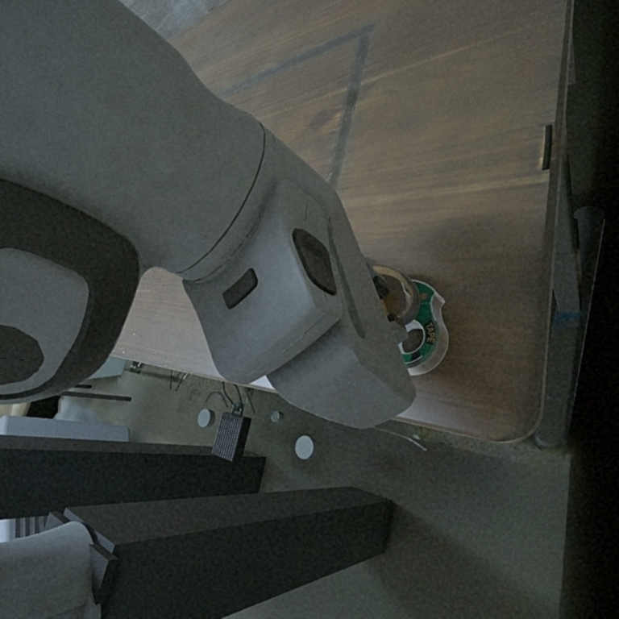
(1) Is the point at [589, 213] or the scissors at pixel [408, 317] the nearer one?
Solution: the scissors at pixel [408, 317]
(2) Is the point at [257, 462] or the point at [349, 506] the nearer one?
Solution: the point at [349, 506]
(3) Is the point at [604, 288] or the point at [472, 184] the nearer one?
Solution: the point at [472, 184]
(4) Is the point at [162, 41] or the point at [568, 594] the nearer one?
Solution: the point at [162, 41]
(5) Roughly how far is the point at [162, 41] from the scissors at pixel [408, 317] in the actual scene?
Solution: 23.9 cm
